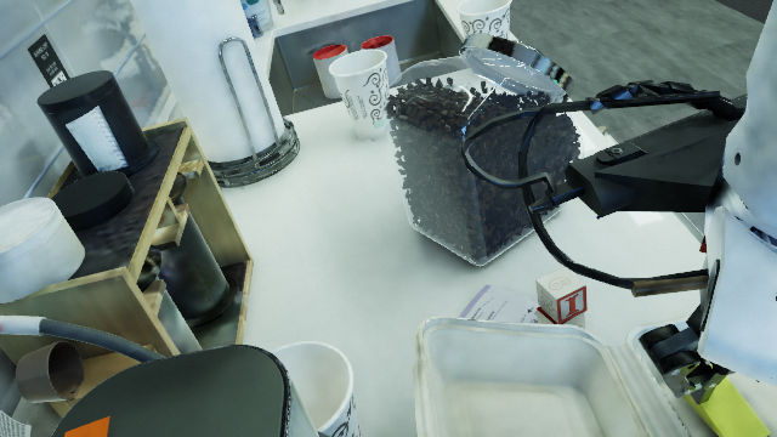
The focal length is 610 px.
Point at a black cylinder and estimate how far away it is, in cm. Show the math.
Position in the image: (95, 137)
Edges: (63, 144), (132, 111)
Span in the image = √((132 − 63)² + (144 − 111)²) = 76 px
True span ≈ 6.6 cm
Depth = focal length × true span ÷ span in the image = 610 × 6.6 ÷ 76 = 53.0 cm
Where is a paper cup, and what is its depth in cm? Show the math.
Position in the image: (358, 78)
Edges: (357, 51), (361, 138)
Span in the image = √((361 − 357)² + (138 − 51)²) = 87 px
True span ≈ 13.3 cm
Depth = focal length × true span ÷ span in the image = 610 × 13.3 ÷ 87 = 93.3 cm
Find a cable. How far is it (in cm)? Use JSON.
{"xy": [71, 333], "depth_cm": 33.4}
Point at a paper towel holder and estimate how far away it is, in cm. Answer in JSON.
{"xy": [285, 137], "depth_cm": 93.5}
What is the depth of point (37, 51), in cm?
63.7
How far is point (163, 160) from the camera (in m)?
0.571
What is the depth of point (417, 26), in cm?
158.0
